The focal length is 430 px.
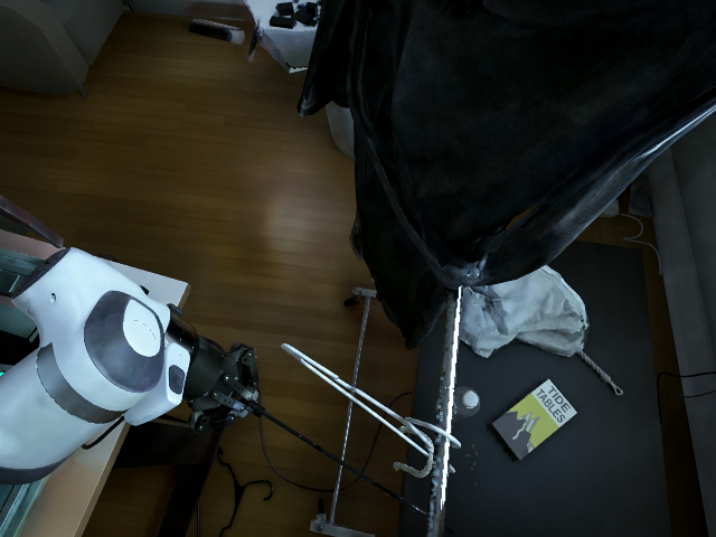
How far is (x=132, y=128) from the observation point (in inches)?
72.63

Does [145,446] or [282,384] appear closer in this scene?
[145,446]

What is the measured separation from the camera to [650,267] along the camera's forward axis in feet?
5.406

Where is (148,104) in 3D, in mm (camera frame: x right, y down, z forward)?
(-949, -741, 1899)

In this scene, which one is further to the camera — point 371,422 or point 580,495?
point 371,422

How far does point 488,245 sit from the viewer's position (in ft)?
1.947

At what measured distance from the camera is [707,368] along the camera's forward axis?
1381 mm

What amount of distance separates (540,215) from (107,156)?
72.75 inches

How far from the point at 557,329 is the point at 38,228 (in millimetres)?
1067

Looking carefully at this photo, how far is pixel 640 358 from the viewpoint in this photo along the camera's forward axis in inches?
41.22

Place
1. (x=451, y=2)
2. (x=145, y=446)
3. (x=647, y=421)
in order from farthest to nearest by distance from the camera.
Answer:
(x=647, y=421), (x=145, y=446), (x=451, y=2)

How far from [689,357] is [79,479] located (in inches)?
68.59

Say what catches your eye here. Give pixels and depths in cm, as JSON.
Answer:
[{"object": "white hanger", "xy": [295, 352], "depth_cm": 67.9}, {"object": "clothes rack", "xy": [442, 408], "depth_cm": 58.7}, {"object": "book", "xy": [529, 422], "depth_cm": 96.3}]

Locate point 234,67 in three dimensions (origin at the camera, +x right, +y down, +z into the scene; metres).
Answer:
(-0.586, -0.951, 2.001)

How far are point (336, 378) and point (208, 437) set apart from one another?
0.702 meters

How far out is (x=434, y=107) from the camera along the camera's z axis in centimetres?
49.7

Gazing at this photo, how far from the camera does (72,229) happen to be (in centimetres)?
164.1

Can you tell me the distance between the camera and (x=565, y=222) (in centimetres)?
48.2
